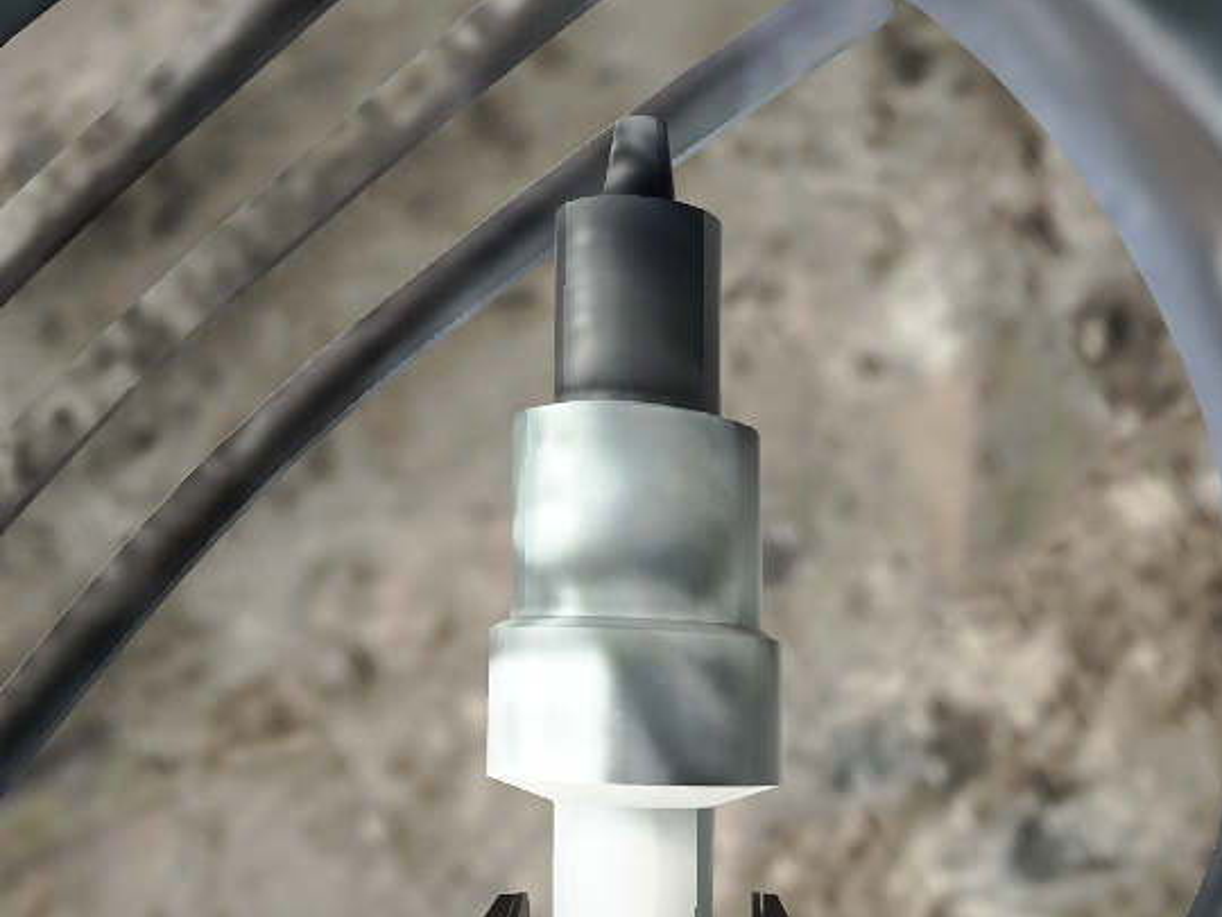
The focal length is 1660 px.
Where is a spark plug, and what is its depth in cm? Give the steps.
Position in the image: (627, 442)
Edges: (488, 707), (782, 707)
Size in the image = 782 - 488 = 294 px
Physical size ~ 2.1 cm
Depth = focal length * physical size / size in the image = 1660 * 2.1 / 294 = 11.9 cm
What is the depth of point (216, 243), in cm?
20.2
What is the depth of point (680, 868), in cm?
11.7
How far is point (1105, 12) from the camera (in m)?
0.187
